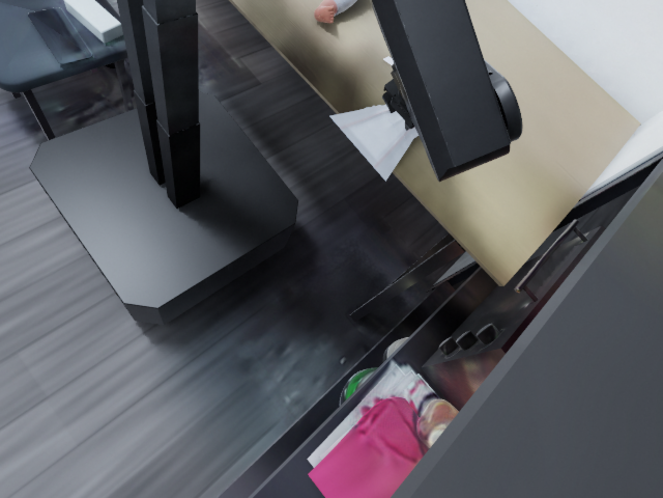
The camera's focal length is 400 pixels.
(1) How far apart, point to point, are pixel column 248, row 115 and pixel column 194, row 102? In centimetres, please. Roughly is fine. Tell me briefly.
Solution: Roughly 88 centimeters in a straight line.
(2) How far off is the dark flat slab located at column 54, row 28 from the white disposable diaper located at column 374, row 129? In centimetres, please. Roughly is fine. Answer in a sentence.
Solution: I'd say 98 centimeters.
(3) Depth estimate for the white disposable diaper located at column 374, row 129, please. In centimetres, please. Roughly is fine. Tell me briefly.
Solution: Roughly 89 centimeters.
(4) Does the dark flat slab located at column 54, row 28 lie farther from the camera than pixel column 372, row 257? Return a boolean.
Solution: False
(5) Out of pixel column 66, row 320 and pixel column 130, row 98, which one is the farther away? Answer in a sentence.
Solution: That's pixel column 130, row 98.
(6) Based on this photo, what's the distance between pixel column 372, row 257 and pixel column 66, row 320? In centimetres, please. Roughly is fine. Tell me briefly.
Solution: Best guess: 106 centimeters.
